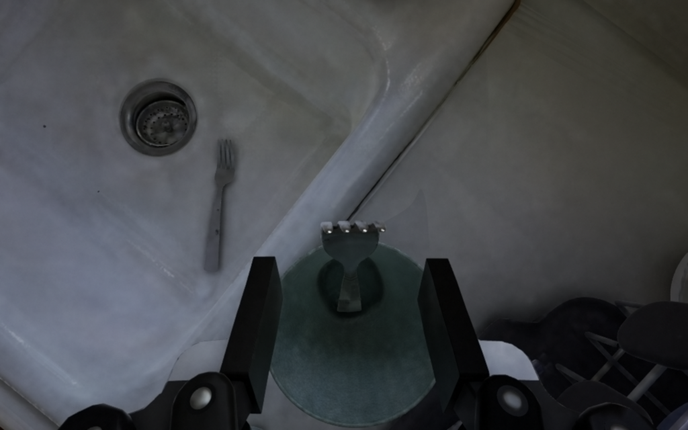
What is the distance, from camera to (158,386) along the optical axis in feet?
0.861

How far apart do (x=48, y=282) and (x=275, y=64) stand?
0.371m

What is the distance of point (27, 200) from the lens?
1.364ft

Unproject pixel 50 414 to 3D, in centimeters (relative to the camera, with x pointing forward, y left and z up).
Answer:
(26.3, 23.9, -16.3)

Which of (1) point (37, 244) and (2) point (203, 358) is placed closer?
(2) point (203, 358)

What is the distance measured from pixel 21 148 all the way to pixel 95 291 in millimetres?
283

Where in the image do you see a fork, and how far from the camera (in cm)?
(349,249), 15.3 cm

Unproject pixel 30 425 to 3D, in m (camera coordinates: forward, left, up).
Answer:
(0.278, 0.271, -0.182)

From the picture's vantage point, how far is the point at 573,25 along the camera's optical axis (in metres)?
0.287

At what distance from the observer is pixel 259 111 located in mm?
471

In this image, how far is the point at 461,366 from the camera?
0.072 m

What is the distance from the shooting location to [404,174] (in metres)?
0.283

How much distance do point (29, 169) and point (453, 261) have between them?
58.0 centimetres

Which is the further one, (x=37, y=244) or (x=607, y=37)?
(x=37, y=244)

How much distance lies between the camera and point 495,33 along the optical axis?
28.5 cm

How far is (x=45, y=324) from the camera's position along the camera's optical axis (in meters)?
0.290

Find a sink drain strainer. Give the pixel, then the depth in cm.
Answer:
(163, 127), 49.9 cm

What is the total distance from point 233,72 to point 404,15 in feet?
0.963

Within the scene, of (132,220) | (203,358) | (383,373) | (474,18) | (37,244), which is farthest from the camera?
(132,220)
